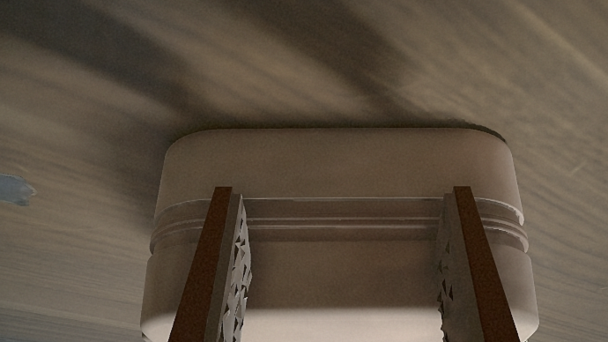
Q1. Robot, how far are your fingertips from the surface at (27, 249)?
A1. 159 millimeters

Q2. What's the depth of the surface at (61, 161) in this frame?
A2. 183 millimeters

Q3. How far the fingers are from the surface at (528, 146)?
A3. 66 millimeters

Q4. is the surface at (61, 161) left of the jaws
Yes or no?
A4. yes

